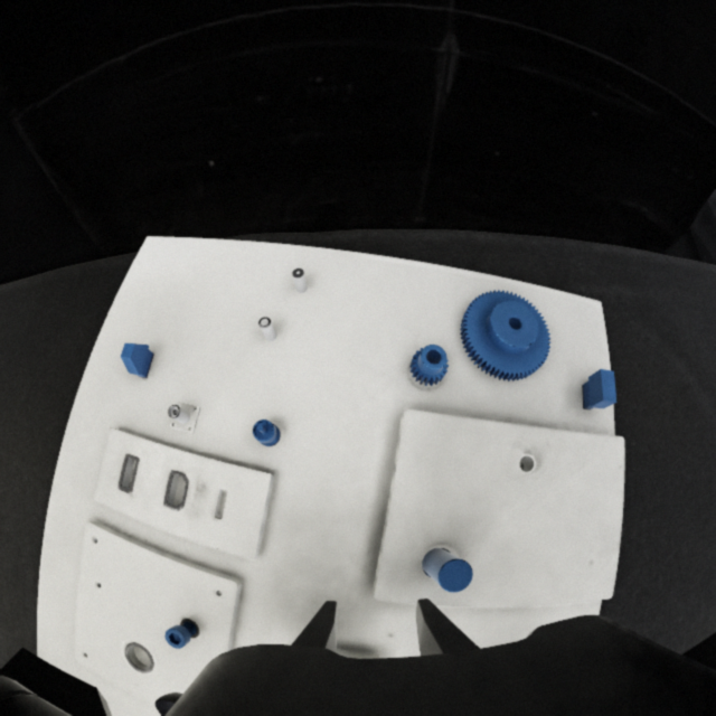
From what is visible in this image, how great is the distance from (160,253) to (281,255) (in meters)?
0.107

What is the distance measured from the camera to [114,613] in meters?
0.147

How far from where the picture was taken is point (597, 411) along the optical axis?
20.7 centimetres

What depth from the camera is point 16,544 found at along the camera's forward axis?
167 millimetres

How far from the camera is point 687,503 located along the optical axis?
18.2cm

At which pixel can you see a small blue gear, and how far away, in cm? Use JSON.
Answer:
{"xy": [427, 366], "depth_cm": 19.8}

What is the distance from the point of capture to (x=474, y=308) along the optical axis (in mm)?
225

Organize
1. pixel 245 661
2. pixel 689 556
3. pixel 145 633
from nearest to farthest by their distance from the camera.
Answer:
pixel 245 661, pixel 145 633, pixel 689 556

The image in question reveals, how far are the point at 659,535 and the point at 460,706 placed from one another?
28.8 centimetres

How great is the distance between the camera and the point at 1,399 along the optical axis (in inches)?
8.36

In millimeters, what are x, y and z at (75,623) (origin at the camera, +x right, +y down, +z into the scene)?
(-187, 176, 139)

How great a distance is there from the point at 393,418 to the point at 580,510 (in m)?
0.128

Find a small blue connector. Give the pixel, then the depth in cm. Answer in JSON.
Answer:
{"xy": [269, 436], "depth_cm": 19.0}

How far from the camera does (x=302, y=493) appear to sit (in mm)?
190

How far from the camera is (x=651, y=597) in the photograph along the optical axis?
0.517 feet

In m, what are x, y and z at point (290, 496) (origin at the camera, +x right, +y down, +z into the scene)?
(-0.038, 0.077, 0.190)

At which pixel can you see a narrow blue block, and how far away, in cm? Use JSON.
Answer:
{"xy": [133, 364], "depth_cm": 19.7}

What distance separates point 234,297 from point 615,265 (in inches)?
12.79

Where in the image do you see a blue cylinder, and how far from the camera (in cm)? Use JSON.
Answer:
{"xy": [450, 566], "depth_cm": 13.2}

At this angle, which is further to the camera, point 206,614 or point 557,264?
point 557,264

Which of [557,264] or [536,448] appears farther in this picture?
[557,264]

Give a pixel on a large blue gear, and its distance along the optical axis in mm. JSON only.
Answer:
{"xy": [500, 351], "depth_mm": 213}

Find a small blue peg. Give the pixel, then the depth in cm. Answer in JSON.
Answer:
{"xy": [172, 637], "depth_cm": 13.4}
